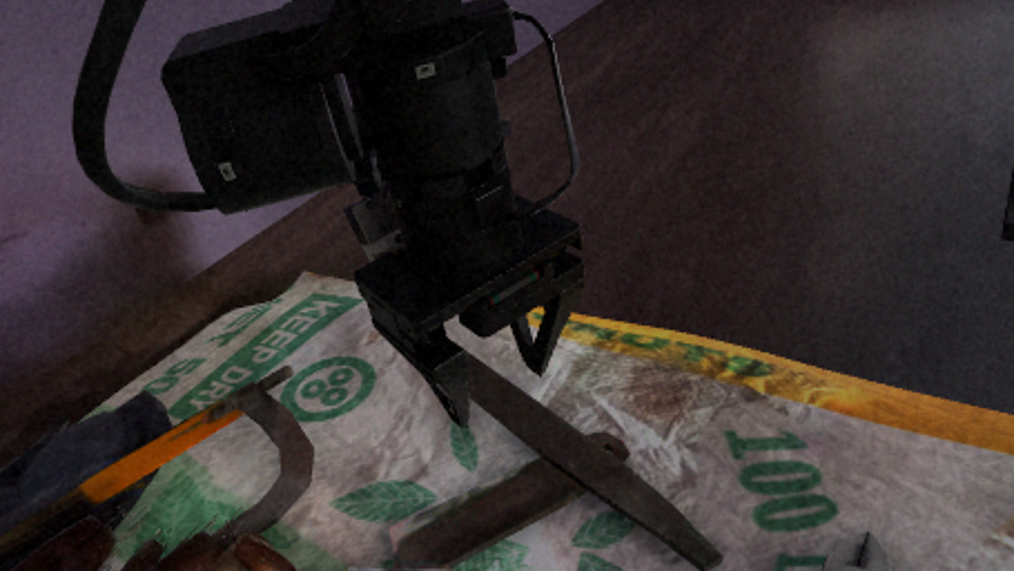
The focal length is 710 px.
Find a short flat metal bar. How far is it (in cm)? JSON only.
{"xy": [486, 518], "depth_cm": 35.8}
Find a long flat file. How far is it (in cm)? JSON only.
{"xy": [582, 467], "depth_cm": 36.2}
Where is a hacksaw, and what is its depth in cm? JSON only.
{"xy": [293, 438], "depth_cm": 43.1}
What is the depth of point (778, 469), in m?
0.348
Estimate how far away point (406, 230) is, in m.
0.326
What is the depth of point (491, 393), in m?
0.421
